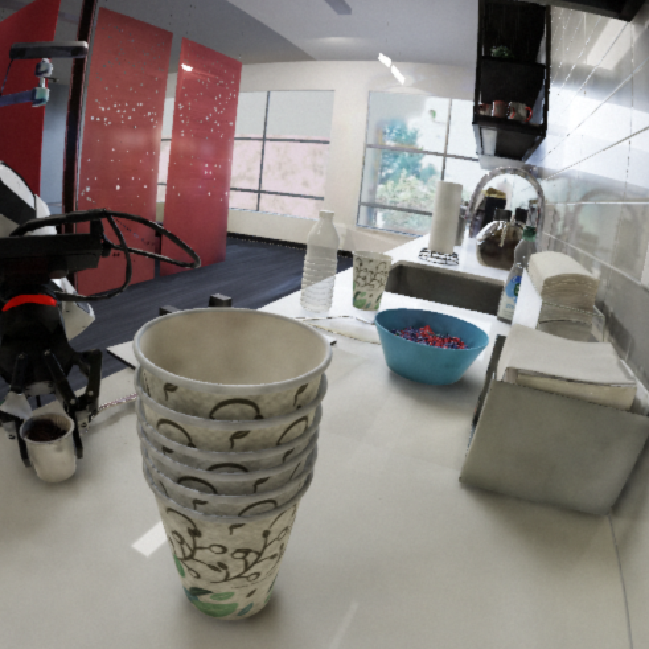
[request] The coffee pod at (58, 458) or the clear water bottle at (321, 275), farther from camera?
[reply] The clear water bottle.
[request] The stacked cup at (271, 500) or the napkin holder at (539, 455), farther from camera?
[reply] The napkin holder.
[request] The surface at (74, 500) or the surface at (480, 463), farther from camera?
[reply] The surface at (480, 463).
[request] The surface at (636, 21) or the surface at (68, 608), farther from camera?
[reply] The surface at (636, 21).
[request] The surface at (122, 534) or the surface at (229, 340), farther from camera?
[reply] The surface at (122, 534).
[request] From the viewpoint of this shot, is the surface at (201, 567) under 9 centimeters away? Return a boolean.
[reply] False
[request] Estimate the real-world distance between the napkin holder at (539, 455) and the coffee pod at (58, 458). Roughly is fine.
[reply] 41 centimeters.
